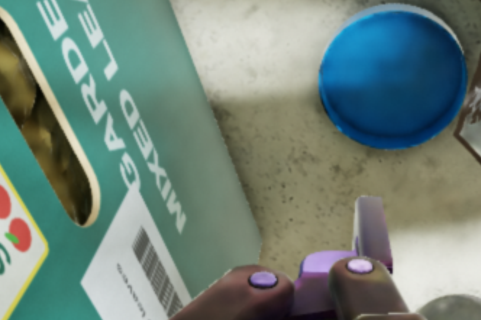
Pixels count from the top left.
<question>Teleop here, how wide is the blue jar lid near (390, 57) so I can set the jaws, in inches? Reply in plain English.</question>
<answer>The blue jar lid near (390, 57) has a width of 3.8 in.</answer>
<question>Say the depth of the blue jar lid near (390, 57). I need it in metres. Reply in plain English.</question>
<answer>Measured from the camera, the blue jar lid near (390, 57) is 0.425 m away.</answer>
